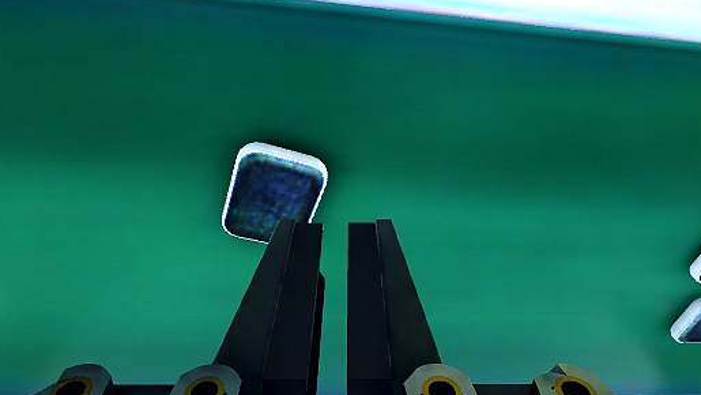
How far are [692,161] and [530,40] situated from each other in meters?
0.107

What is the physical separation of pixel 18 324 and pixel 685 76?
33.8 centimetres

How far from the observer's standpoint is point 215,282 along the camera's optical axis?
0.231 metres

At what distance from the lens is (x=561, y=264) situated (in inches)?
9.52

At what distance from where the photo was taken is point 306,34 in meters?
0.158

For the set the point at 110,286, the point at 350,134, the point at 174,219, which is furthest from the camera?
the point at 110,286

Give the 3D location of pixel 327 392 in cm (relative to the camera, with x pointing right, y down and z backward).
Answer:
(-1.6, 13.4, -30.4)

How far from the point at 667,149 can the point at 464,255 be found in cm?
10.2

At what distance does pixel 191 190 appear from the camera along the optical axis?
7.66 inches

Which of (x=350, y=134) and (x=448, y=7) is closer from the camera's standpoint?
(x=448, y=7)

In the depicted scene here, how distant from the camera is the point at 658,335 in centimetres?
29.1

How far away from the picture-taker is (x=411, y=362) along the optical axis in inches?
3.01

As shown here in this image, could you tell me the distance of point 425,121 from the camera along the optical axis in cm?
18.3

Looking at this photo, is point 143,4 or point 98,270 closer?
point 143,4

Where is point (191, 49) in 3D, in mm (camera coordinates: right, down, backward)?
(-56, -52, -159)

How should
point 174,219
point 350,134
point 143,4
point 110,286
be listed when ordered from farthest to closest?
point 110,286, point 174,219, point 350,134, point 143,4

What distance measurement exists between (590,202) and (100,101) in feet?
0.714

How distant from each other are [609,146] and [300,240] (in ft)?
0.507

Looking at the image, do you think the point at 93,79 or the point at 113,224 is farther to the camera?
the point at 113,224

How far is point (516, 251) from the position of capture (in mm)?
233

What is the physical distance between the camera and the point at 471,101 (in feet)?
0.587

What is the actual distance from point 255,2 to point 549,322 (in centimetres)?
24.2

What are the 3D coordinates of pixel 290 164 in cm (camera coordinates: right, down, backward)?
(-2.4, -1.3, -17.7)
